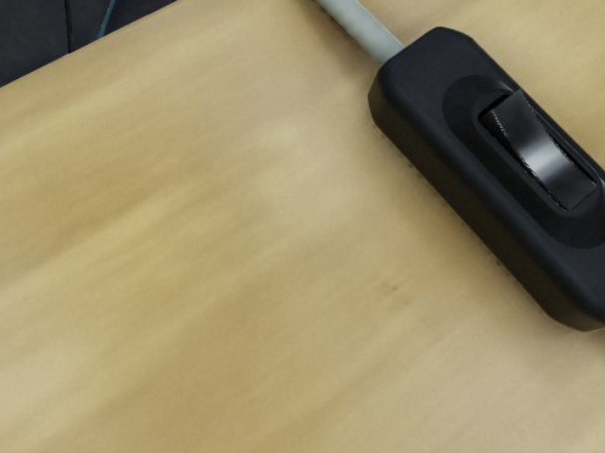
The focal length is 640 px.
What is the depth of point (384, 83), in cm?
12.1
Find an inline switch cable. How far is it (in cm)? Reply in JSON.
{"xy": [380, 44], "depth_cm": 13.0}
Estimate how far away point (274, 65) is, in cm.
13.8
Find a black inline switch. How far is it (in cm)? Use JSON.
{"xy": [494, 161], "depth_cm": 11.2}
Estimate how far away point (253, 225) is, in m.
0.124
